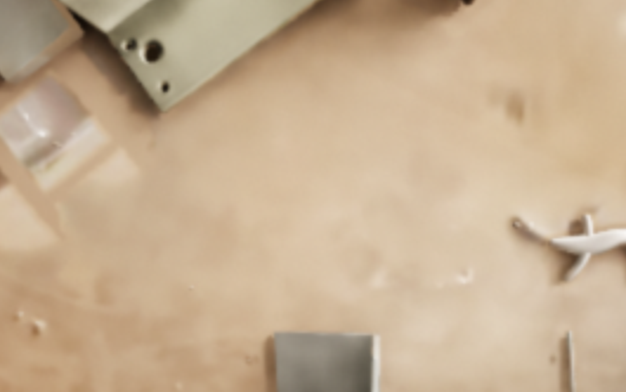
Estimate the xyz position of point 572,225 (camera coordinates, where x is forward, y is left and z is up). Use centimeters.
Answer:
(17.9, -9.9, -1.1)

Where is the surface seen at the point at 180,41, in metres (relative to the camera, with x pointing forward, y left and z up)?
(0.198, 0.046, 0.054)

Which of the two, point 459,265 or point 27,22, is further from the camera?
point 27,22

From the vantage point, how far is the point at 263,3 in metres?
0.194

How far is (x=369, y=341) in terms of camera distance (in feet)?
0.601

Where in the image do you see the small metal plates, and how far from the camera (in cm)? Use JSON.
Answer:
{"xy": [313, 355], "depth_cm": 18.7}

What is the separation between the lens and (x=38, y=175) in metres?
0.209

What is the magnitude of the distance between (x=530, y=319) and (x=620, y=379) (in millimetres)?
42

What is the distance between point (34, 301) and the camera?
20.7 centimetres

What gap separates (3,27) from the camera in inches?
8.15

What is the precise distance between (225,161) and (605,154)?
5.65 inches

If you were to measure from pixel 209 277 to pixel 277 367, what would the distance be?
4.4 centimetres

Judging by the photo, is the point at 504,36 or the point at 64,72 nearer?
the point at 504,36

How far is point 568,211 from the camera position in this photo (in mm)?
180

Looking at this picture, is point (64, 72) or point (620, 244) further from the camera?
point (64, 72)

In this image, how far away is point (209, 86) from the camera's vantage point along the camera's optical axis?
20.2 cm

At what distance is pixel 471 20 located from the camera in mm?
190

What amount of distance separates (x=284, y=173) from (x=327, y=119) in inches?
1.02
